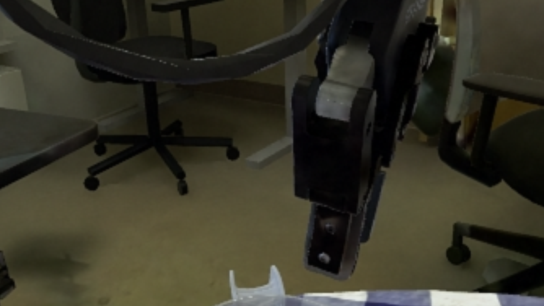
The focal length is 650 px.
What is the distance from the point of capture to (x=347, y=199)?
0.783ft

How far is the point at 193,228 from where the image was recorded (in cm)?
213.2

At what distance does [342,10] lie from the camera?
0.736 feet

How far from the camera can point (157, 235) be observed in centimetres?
209.5

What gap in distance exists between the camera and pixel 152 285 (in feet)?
5.970

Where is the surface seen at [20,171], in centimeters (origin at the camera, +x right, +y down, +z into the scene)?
(-22.3, 1.7, 55.3)

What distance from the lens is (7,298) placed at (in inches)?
69.46

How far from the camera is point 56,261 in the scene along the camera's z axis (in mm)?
1951

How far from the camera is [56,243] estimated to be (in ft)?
6.746

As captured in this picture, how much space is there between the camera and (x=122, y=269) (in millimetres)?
1902
